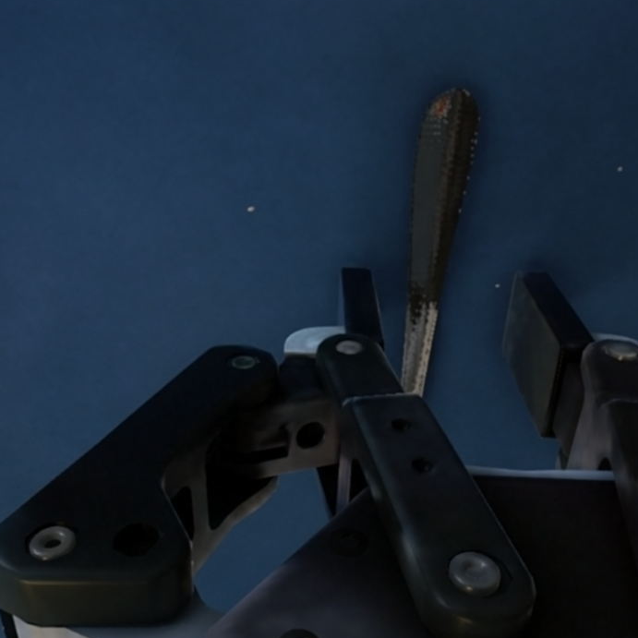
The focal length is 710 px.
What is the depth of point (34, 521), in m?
0.086
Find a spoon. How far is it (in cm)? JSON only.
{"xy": [454, 138], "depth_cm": 15.5}
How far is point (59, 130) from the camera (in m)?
0.161
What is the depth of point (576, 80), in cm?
15.2
